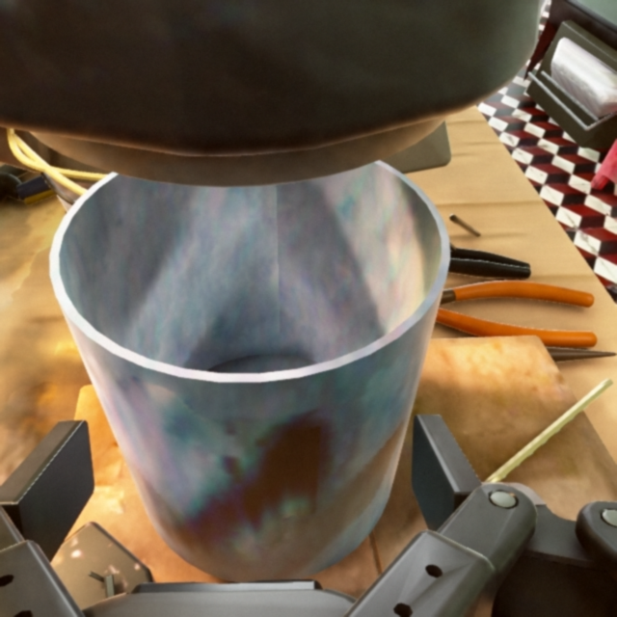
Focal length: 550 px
Which one is less deep in the scene, the thin rod located at (510, 465) or the pliers located at (532, 287)?
The thin rod is closer to the camera.
Not the pixel distance, the real one: how far is pixel (534, 578) from the thin rod located at (510, 465)?
About 112 mm.
Find the depth of pixel (574, 48).
About 1592 mm from the camera.
Say how far the pliers located at (532, 287) is from pixel (412, 164).
The distance is about 125 mm.
50 mm — is pixel (1, 571) closer than that to the camera? (yes/no)
No.
I want to know how far pixel (412, 164) is from the camera.
Approximately 222 mm.
is the camera less than 70 mm away from pixel (534, 578)
(yes/no)
No.
What's the distance to pixel (573, 58) from the camera position?
Its depth is about 1541 mm.
